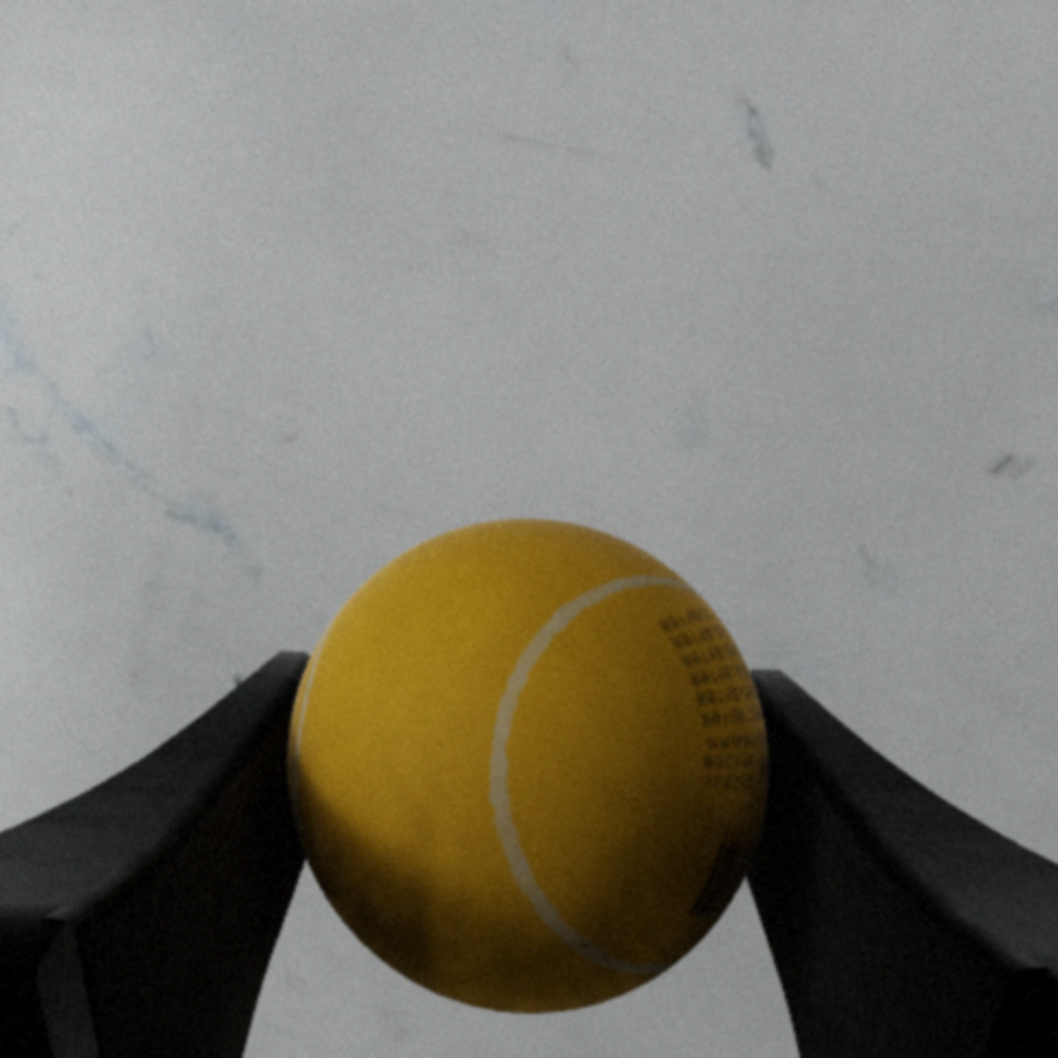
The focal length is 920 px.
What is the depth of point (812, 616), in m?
0.23
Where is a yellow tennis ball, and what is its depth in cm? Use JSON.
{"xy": [541, 781], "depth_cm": 8.7}
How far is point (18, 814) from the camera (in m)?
0.24
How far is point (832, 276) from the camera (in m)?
0.23
